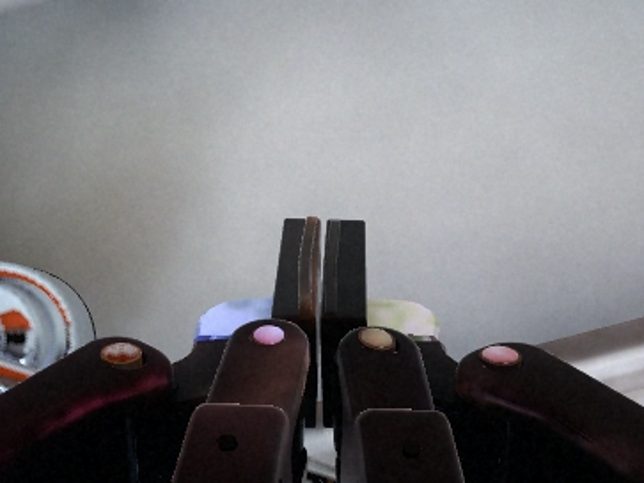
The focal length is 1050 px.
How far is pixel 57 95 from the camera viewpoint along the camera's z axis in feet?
0.936

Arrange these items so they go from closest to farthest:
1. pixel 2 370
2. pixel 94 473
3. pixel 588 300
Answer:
pixel 94 473
pixel 2 370
pixel 588 300

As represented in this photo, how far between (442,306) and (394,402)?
14.0 centimetres

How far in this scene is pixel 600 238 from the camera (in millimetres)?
280

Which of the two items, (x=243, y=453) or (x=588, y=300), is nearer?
(x=243, y=453)

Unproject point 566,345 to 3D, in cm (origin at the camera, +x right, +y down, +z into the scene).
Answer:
(6.4, 2.7, 27.5)

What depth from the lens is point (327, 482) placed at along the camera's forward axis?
165mm

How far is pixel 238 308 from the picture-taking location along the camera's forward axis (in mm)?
168

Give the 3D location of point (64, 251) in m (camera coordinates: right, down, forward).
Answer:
(-0.068, 0.003, 0.280)

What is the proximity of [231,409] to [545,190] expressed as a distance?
0.169 meters

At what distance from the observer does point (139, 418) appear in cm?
14.5

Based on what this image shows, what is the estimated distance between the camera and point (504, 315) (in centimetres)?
27.7

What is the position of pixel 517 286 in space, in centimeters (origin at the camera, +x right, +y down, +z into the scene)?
(5.2, 1.2, 27.8)

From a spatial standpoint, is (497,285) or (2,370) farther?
(497,285)

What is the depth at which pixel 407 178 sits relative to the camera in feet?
0.925

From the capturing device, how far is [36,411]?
13.6 cm

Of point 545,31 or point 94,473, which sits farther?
point 545,31

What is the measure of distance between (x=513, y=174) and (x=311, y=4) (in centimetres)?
7.2

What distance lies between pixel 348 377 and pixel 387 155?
14.5cm

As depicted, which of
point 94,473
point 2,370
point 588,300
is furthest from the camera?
point 588,300

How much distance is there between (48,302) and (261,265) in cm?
5.6

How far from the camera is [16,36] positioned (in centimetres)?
28.7

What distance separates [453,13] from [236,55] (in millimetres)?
60
